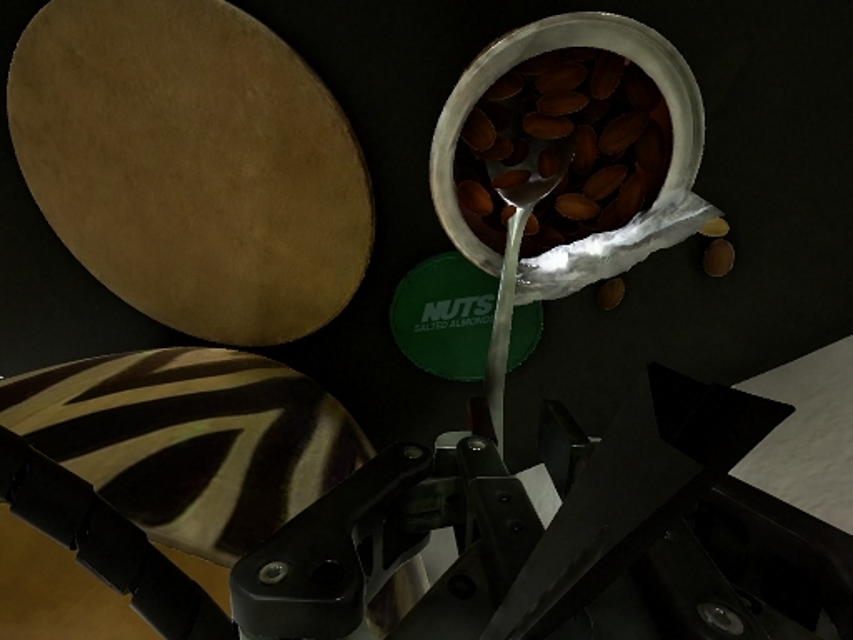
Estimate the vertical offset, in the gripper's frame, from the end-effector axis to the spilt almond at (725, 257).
0.061 m up
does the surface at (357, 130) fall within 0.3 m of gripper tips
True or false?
true
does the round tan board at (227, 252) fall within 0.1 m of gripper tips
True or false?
false
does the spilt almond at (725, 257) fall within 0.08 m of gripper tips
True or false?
false
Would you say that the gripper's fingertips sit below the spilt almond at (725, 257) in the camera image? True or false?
true
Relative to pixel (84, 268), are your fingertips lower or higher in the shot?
lower
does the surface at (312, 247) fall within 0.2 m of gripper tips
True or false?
true
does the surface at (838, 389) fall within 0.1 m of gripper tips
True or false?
false
